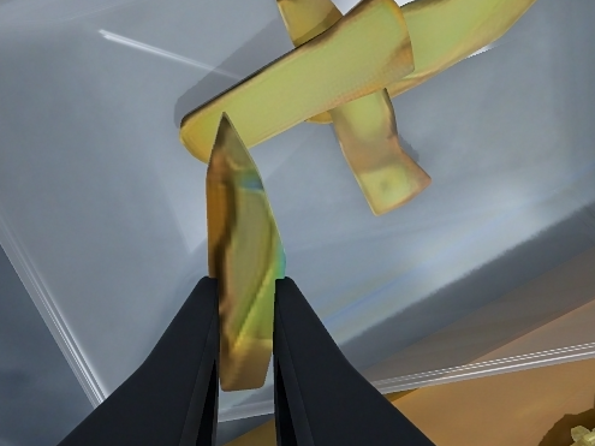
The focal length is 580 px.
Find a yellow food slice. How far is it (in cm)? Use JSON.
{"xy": [315, 75], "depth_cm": 17.3}
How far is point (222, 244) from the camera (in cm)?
10.1
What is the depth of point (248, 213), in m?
0.097
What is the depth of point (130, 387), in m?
0.070
